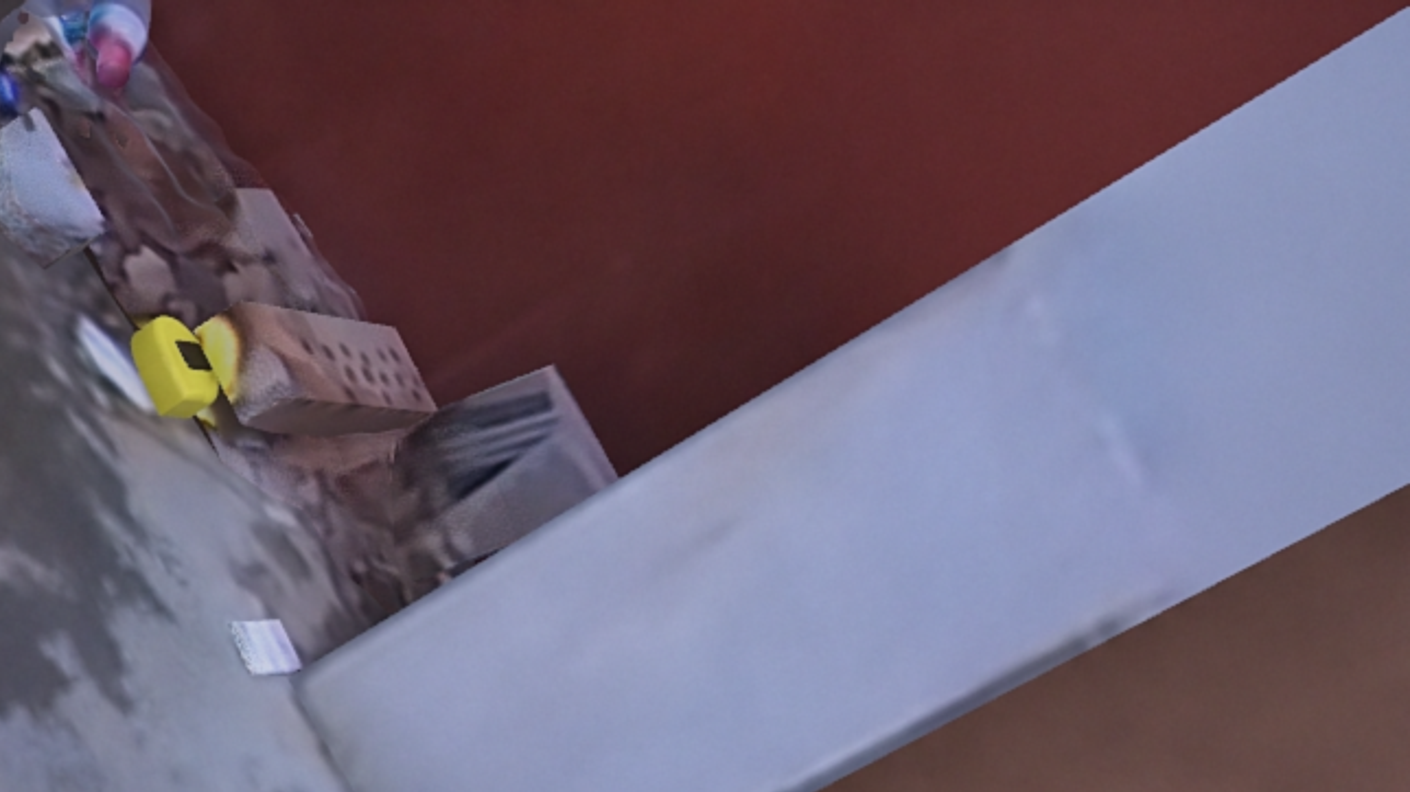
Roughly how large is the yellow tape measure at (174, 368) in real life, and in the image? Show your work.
Real span: about 7.9 cm
Endpoints: (151, 321), (196, 413)
Span in the image = sqrt((196 - 151)^2 + (413 - 321)^2) = 102 px
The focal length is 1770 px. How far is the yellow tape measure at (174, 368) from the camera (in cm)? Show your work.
Distance from the camera = focal length * real span / span in the image = 1770 * 7.9 / 102 = 137.1 cm
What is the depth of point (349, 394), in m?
1.476
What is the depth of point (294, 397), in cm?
138.2
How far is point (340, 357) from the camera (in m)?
1.500
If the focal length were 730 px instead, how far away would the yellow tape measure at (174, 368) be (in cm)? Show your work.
Distance from the camera = focal length * real span / span in the image = 730 * 7.9 / 102 = 56.5 cm
